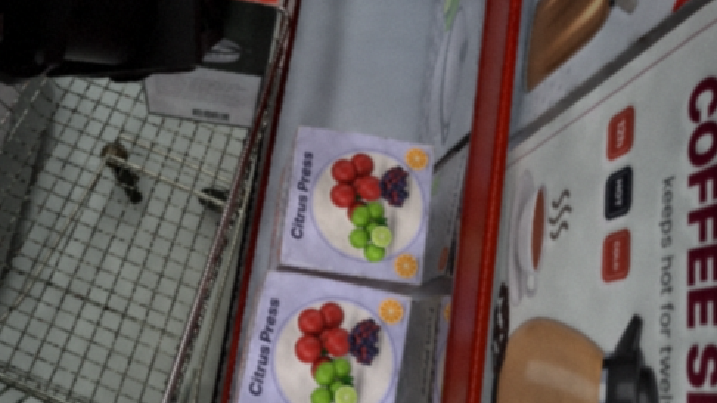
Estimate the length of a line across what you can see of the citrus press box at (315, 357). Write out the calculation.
Actual size: about 11.6 cm
Endpoints: (243, 343), (399, 375)
Size in pixels = sqrt((399 - 243)^2 + (375 - 343)^2) = 159 px
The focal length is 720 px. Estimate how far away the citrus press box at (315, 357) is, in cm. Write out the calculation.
Distance = focal length * actual size / size in pixels = 720 * 11.6 / 159 = 52.5 cm
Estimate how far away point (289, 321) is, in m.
0.524
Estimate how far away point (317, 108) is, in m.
0.733
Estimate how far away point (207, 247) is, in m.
1.465
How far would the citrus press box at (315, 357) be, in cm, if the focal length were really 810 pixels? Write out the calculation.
Distance = focal length * actual size / size in pixels = 810 * 11.6 / 159 = 59.1 cm
